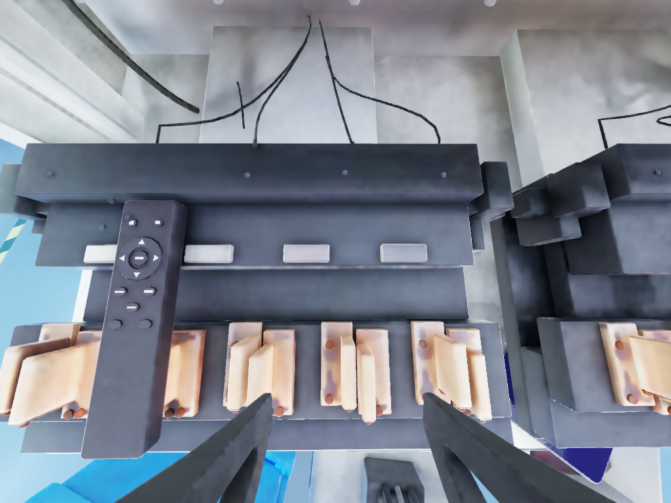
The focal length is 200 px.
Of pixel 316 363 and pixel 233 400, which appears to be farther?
pixel 316 363

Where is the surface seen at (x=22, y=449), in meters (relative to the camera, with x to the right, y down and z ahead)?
(-0.244, 0.154, 0.154)

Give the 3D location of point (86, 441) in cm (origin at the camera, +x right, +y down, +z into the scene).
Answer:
(-13.9, 10.6, 11.0)

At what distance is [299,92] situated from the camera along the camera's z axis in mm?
260

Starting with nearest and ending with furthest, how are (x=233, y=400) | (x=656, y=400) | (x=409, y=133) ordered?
(x=233, y=400)
(x=656, y=400)
(x=409, y=133)

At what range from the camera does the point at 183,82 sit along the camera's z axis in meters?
0.303

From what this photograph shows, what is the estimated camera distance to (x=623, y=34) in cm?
28.2

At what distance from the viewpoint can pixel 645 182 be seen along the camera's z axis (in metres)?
0.139

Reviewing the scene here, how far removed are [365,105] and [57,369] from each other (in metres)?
0.371

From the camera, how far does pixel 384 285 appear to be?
0.175 m

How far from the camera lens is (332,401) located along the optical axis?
0.139m

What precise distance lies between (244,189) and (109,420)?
0.506 feet

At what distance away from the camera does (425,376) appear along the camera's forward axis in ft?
0.471

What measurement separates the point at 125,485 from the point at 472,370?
2.187 ft

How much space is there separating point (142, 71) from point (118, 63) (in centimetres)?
16.0

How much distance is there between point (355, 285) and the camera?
175mm

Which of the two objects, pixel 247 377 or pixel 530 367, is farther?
pixel 530 367
